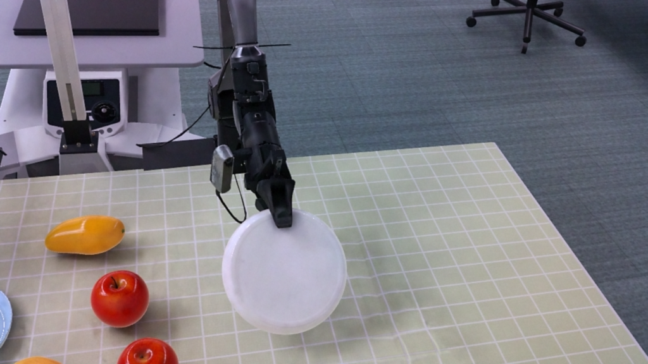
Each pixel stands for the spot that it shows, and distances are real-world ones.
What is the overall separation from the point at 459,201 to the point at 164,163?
1.861 feet

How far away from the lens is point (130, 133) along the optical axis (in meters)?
1.39

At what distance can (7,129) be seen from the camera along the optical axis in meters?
1.42

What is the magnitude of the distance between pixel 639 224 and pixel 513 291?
61.49 inches

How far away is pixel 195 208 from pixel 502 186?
0.59 m

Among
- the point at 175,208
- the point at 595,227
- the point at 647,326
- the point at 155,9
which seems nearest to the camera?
the point at 175,208

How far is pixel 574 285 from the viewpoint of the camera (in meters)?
1.06

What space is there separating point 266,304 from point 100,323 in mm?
255

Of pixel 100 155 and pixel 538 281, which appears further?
pixel 100 155

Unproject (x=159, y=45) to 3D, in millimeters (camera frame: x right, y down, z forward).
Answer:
(-383, -318, 1495)

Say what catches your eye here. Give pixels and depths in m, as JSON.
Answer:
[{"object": "white plate", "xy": [314, 266], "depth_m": 0.922}, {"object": "red apple", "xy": [115, 298], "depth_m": 0.889}]

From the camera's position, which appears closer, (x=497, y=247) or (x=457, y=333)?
(x=457, y=333)

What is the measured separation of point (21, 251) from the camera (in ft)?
3.40

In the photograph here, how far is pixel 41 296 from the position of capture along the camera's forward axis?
97.0cm

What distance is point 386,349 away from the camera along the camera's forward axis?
0.94 meters

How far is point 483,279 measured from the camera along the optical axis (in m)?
1.06

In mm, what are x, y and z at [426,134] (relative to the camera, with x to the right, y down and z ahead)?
(431, -199, 2715)

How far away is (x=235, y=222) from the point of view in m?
1.12
